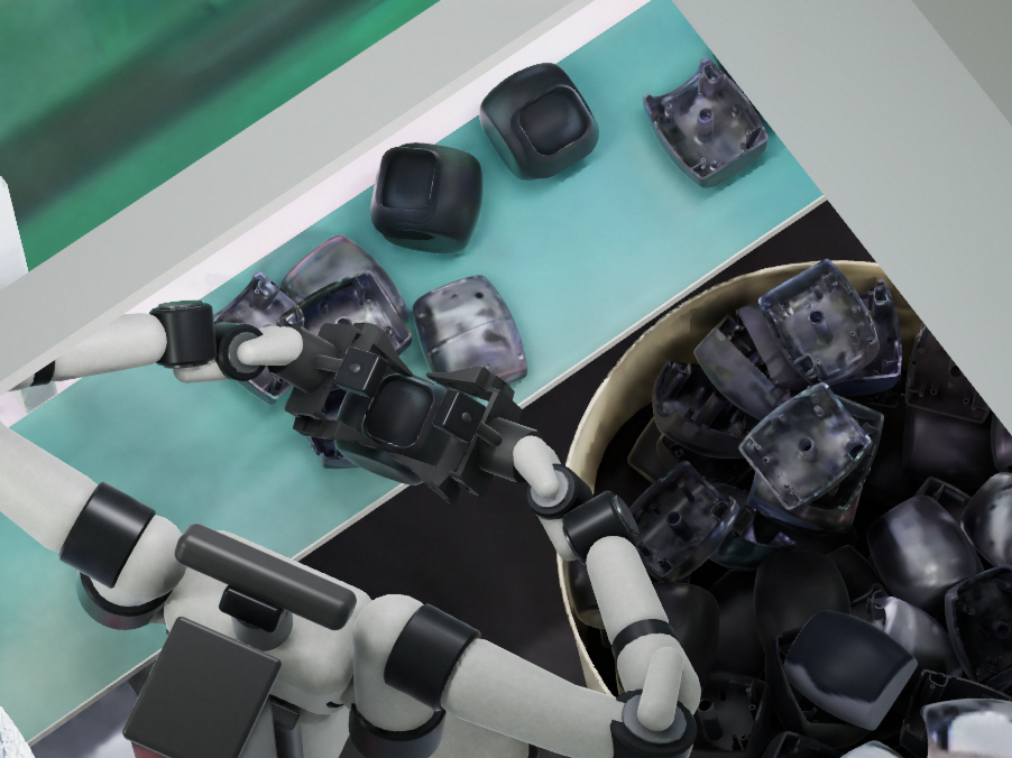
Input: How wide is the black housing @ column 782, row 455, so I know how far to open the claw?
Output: 0.12 meters
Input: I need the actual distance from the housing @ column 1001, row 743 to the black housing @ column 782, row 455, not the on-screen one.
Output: 0.41 meters
